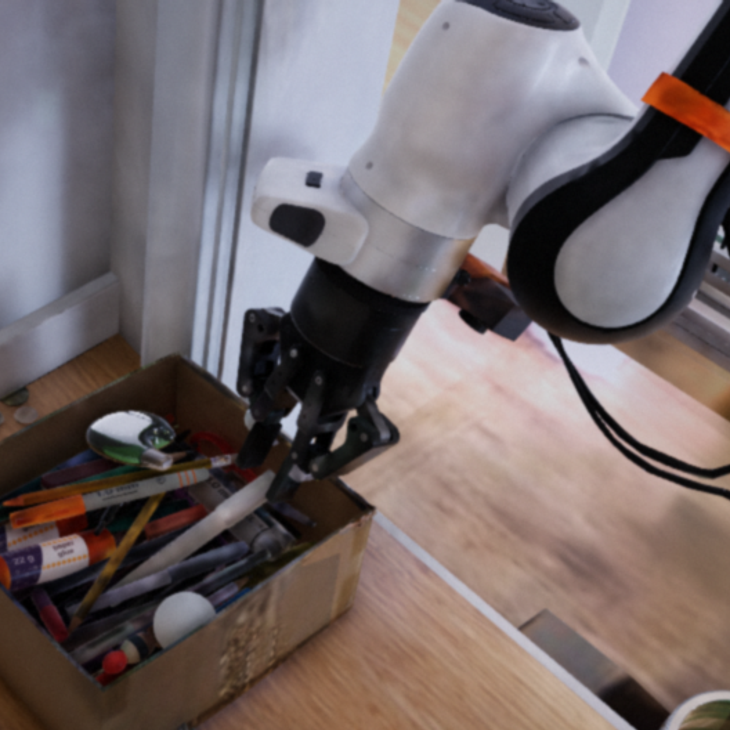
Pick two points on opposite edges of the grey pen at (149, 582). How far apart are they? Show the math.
True span ≈ 10.7 cm
Edges: (94, 603), (247, 546)
Span in pixels = √((247 - 94)² + (603 - 546)²) = 163 px
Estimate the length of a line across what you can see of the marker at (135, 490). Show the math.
True span ≈ 8.7 cm
Edges: (84, 503), (208, 472)
Span in pixels = √((208 - 84)² + (503 - 472)²) = 128 px
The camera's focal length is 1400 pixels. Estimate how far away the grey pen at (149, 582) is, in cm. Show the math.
Distance = focal length × true span / span in pixels = 1400 × 10.7 / 163 = 91.9 cm
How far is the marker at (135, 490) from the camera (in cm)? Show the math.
Distance = focal length × true span / span in pixels = 1400 × 8.7 / 128 = 95.2 cm
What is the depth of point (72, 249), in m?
1.07
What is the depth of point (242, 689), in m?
0.94
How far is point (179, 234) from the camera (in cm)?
99.8
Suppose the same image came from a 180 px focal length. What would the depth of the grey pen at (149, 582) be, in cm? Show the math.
Distance = focal length × true span / span in pixels = 180 × 10.7 / 163 = 11.8 cm
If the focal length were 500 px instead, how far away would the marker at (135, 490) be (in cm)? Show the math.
Distance = focal length × true span / span in pixels = 500 × 8.7 / 128 = 34.0 cm
